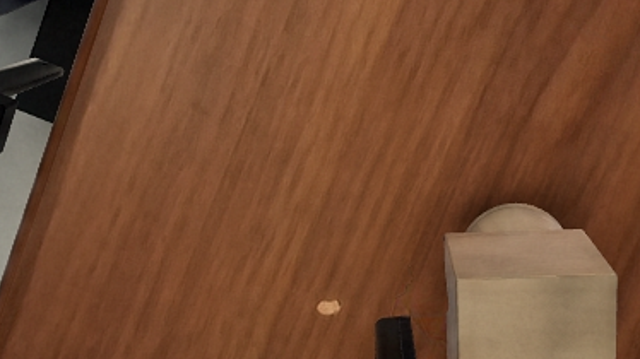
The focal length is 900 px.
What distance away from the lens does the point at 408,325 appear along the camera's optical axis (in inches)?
5.99

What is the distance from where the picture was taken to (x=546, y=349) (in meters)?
0.166

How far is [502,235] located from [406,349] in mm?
54

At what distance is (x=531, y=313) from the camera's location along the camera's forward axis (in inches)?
6.48

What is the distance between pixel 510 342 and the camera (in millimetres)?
166

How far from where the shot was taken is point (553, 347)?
0.545 feet

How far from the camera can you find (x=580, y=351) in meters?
0.166

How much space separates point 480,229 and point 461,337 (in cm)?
5.1

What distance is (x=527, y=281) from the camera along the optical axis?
0.535ft

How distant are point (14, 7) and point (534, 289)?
881 millimetres

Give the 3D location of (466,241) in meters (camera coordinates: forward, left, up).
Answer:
(0.184, -0.030, -0.013)

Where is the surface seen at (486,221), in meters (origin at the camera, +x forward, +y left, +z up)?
(0.214, -0.040, -0.010)

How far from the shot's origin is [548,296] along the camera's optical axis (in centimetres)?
16.4

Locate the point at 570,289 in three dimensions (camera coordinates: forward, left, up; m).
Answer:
(0.163, -0.046, -0.020)

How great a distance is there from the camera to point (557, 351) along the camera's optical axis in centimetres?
16.6

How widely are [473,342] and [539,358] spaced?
0.013 meters
